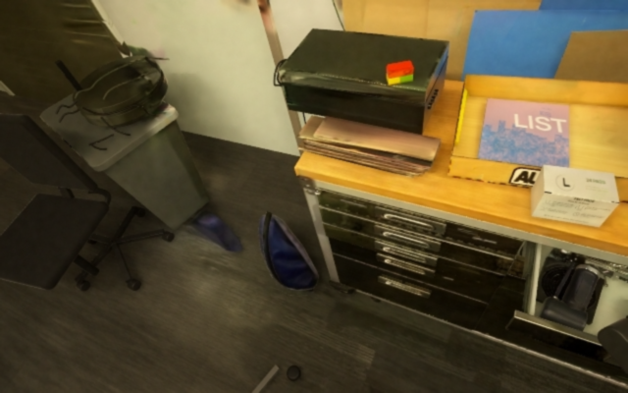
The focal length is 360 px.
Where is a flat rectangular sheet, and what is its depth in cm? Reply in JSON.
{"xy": [400, 146], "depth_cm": 94.9}
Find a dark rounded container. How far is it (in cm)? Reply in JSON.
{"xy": [123, 103], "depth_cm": 166.2}
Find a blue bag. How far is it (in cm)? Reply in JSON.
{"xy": [292, 265], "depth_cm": 170.7}
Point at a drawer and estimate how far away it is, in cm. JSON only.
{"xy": [370, 226], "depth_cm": 112.5}
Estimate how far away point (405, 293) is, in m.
1.415
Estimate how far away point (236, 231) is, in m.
2.157
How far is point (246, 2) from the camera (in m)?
1.685
